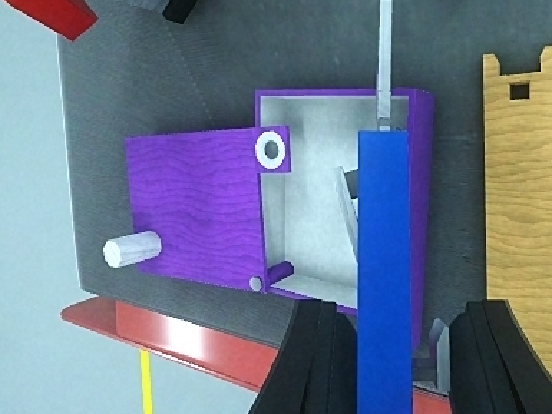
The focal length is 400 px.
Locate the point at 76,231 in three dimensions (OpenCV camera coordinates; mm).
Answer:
(-168, 19, 408)

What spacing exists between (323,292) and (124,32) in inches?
9.71

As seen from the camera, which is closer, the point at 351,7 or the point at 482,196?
the point at 482,196

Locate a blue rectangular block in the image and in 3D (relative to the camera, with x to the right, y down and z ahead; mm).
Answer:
(382, 390), at (24, 39, 86)

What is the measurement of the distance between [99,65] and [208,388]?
1510 mm

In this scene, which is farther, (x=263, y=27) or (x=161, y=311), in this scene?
(x=161, y=311)

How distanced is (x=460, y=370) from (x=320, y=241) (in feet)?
0.473

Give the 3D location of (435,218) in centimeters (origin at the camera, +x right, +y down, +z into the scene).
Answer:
(8.2, 0.6, 19.1)

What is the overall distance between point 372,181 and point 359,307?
29mm

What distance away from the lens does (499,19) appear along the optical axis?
156 millimetres

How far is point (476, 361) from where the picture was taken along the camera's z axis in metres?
0.088

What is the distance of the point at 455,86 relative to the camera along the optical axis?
0.570 feet

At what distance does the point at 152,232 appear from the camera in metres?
0.279

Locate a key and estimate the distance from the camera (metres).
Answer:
[380, 79], 0.108 metres

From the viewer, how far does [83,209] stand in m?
0.394

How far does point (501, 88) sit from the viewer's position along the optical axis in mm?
155

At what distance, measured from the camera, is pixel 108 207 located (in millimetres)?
370

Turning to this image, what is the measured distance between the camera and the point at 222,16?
0.259 m

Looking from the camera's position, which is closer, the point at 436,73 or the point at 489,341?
the point at 489,341
